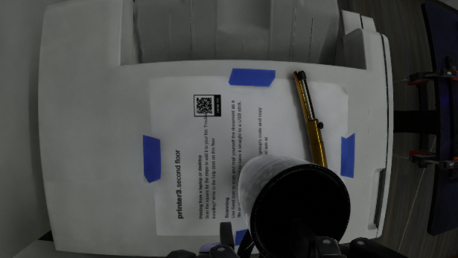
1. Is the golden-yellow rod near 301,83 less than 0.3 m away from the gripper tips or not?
Yes.
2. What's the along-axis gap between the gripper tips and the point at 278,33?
0.251 m.
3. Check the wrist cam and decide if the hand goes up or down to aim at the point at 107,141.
Up.
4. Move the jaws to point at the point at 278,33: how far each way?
0.076 m right, then 0.227 m up.
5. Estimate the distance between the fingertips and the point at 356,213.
0.274 m.
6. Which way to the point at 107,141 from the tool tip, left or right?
Left.
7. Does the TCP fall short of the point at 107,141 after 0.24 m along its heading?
No.
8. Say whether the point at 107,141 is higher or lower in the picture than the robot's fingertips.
Higher.
